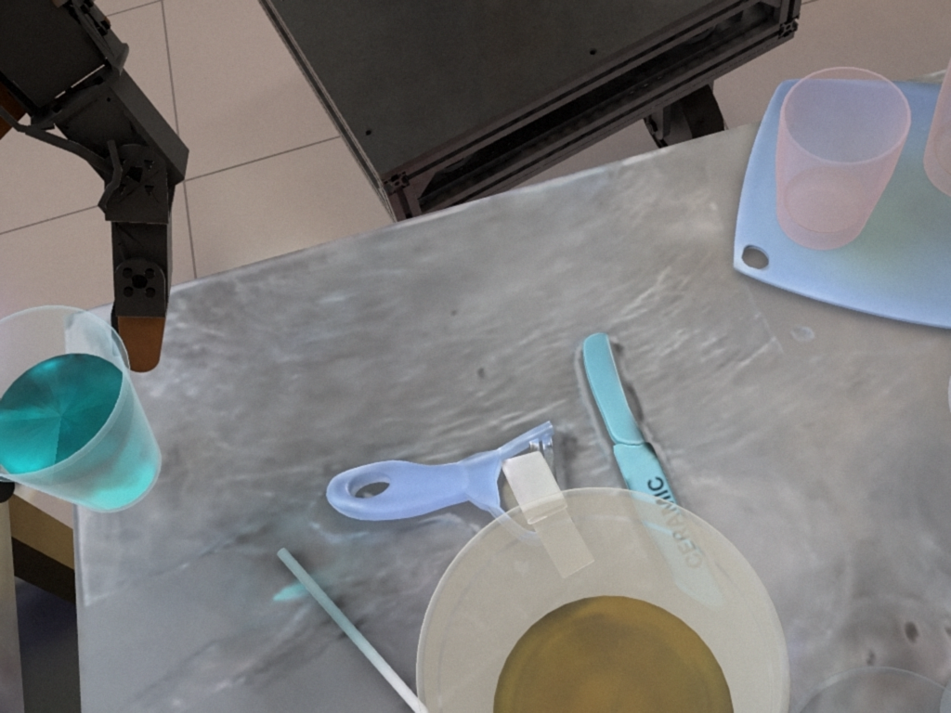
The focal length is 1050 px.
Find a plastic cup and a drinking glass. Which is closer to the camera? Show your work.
Plastic cup: at (86, 388), depth: about 43.6 cm
Drinking glass: at (840, 139), depth: about 58.0 cm
Compare the depths: 43.6 < 58.0
Closer: plastic cup
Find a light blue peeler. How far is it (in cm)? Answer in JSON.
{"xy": [479, 477], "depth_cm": 54.9}
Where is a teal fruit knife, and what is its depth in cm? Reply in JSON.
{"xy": [605, 383], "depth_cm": 56.8}
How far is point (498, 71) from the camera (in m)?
1.139
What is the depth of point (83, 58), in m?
0.376
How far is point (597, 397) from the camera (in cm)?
56.6
